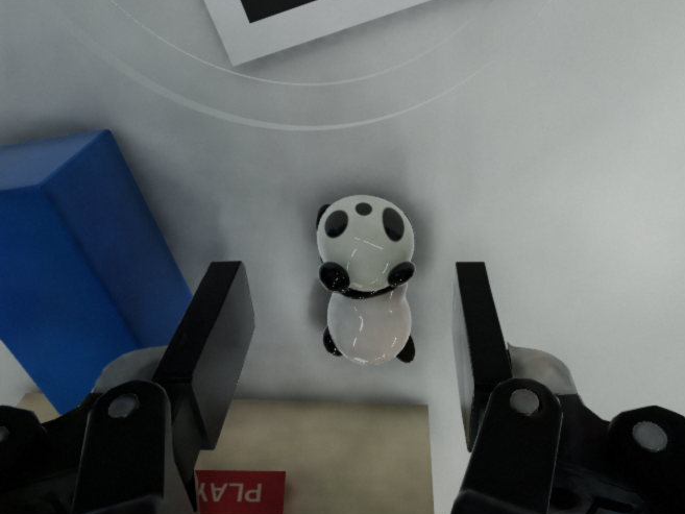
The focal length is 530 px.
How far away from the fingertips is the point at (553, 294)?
5.9 centimeters, roughly.
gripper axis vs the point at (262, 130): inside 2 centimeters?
No
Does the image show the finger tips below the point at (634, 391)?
No.
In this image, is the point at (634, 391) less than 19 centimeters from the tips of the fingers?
Yes
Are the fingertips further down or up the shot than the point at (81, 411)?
The fingertips are further up in the shot.
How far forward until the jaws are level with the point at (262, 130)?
Roughly 1.3 centimeters.
